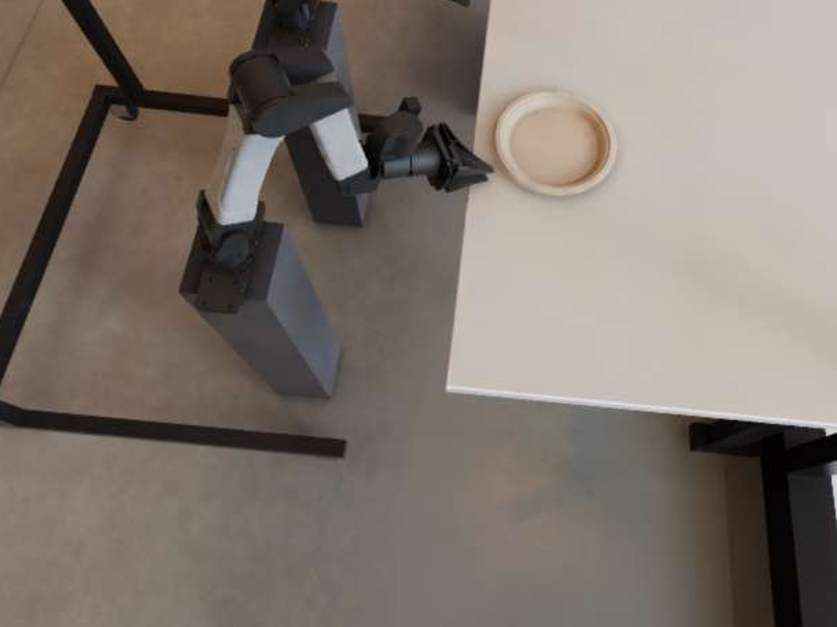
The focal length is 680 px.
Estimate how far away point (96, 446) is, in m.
1.682
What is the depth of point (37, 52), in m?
2.159
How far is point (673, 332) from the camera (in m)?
1.129
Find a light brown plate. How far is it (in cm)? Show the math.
Position in the image: (575, 142)
Opposite edges: (499, 115), (609, 170)
Size in the image = √((609 - 499)² + (170 - 115)²) = 123 px
Physical size ≈ 22.5 cm
Distance from the camera = focal length × physical size / size in the image = 680 × 22.5 / 123 = 124.4 cm
